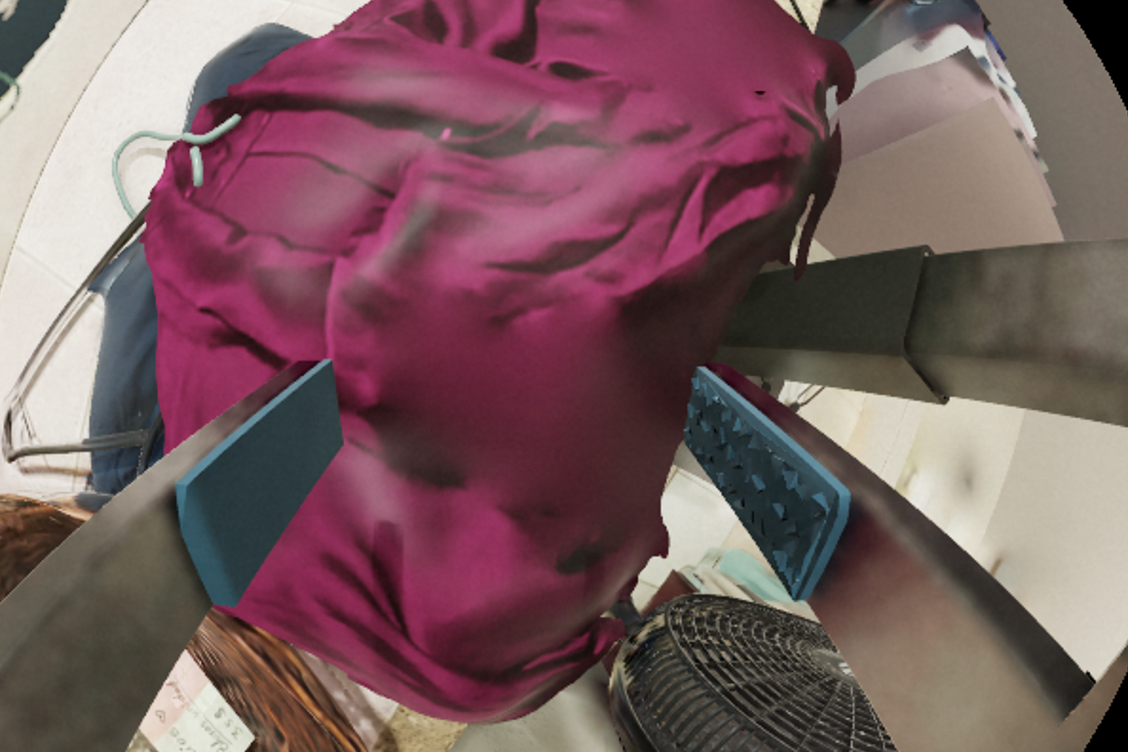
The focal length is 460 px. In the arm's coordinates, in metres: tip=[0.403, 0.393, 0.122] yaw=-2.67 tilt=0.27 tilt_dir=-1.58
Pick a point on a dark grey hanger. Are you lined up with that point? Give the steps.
Dark grey hanger: at (141, 435)
Going straight down, the gripper lands at: (479, 369)
Error right in the image ≈ -0.176 m
Error up in the image ≈ -0.031 m
Image right, in the arm's axes = (cos(yaw), sin(yaw)) = (cos(-2.67), sin(-2.67)) = (-0.891, -0.454)
Image up, in the arm's axes = (-sin(yaw), cos(yaw)) = (0.454, -0.891)
Move = error right · image right + error up · image up = -0.176 · (-0.891, -0.454) + (-0.031) · (0.454, -0.891) = (0.143, 0.108) m
Goal = tip + move = (0.403, 0.393) + (0.143, 0.108) = (0.546, 0.501) m
Distance to move = √(0.143² + 0.108²) = 0.179 m
Lined up (within 0.02 m)? 0.179 ≥ 0.02, so no
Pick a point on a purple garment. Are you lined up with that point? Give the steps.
Purple garment: at (498, 507)
Going straight down, the gripper lands at: (479, 369)
Error right in the image ≈ 0.009 m
Error up in the image ≈ -0.066 m
Image right, in the arm's axes = (cos(yaw), sin(yaw)) = (cos(-2.67), sin(-2.67)) = (-0.891, -0.454)
Image up, in the arm's axes = (-sin(yaw), cos(yaw)) = (0.454, -0.891)
Move = error right · image right + error up · image up = 0.009 · (-0.891, -0.454) + (-0.066) · (0.454, -0.891) = (-0.038, 0.055) m
Goal = tip + move = (0.403, 0.393) + (-0.038, 0.055) = (0.365, 0.448) m
Distance to move = √((-0.038)² + 0.055²) = 0.067 m
Lined up (within 0.02 m)? 0.067 ≥ 0.02, so no
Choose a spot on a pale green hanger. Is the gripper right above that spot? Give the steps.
Pale green hanger: at (120, 190)
Going straight down, the gripper lands at: (479, 369)
Error right in the image ≈ -0.249 m
Error up in the image ≈ 0.121 m
Image right, in the arm's axes = (cos(yaw), sin(yaw)) = (cos(-2.67), sin(-2.67)) = (-0.891, -0.454)
Image up, in the arm's axes = (-sin(yaw), cos(yaw)) = (0.454, -0.891)
Move = error right · image right + error up · image up = -0.249 · (-0.891, -0.454) + 0.121 · (0.454, -0.891) = (0.277, 0.005) m
Goal = tip + move = (0.403, 0.393) + (0.277, 0.005) = (0.680, 0.398) m
Distance to move = √(0.277² + 0.005²) = 0.277 m
Lined up (within 0.02 m)? 0.277 ≥ 0.02, so no
